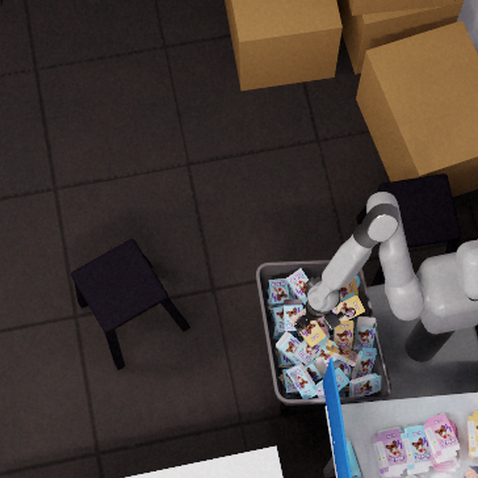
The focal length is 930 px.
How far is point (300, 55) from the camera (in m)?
4.095
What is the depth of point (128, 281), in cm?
357.2
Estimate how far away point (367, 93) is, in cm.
410.3
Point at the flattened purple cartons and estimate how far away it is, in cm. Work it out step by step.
Location: (390, 444)
Opposite edges: (386, 430), (397, 475)
Size in pixels = sqrt((397 - 386)**2 + (475 - 430)**2) = 46 px
Actual size ~ 15.1 cm
Distance from the camera = focal length * actual size / size in pixels = 930 * 15.1 / 46 = 305.3 cm
